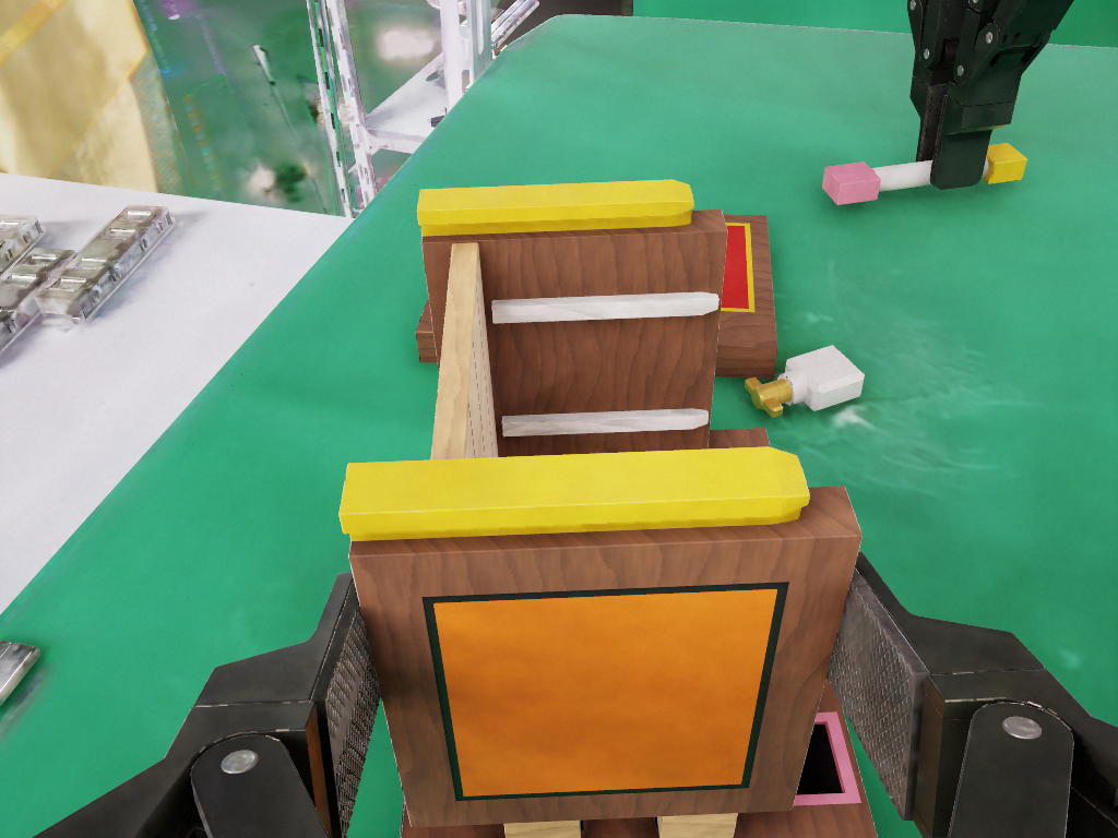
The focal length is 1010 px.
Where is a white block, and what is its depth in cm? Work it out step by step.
Pixel: (818, 384)
Opposite edges: (752, 401), (856, 366)
Size in the image = √((856 - 752)² + (401 - 366)²) = 110 px
Real size ≈ 3.6 cm
Depth = focal length × real size / size in the image = 1010 × 3.6 / 110 = 33.1 cm
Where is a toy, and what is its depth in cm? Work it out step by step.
Pixel: (854, 187)
Opposite edges: (822, 187), (929, 172)
Size in the image = √((929 - 822)² + (187 - 172)²) = 108 px
Real size ≈ 4.4 cm
Depth = focal length × real size / size in the image = 1010 × 4.4 / 108 = 41.1 cm
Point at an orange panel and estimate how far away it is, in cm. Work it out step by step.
Pixel: (558, 709)
Opposite edges: (371, 656), (836, 638)
Size in the image = √((836 - 371)² + (656 - 638)²) = 465 px
Real size ≈ 7.0 cm
Depth = focal length × real size / size in the image = 1010 × 7.0 / 465 = 15.2 cm
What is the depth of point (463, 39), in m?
0.576
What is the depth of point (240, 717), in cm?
11.8
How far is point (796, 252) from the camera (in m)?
0.409
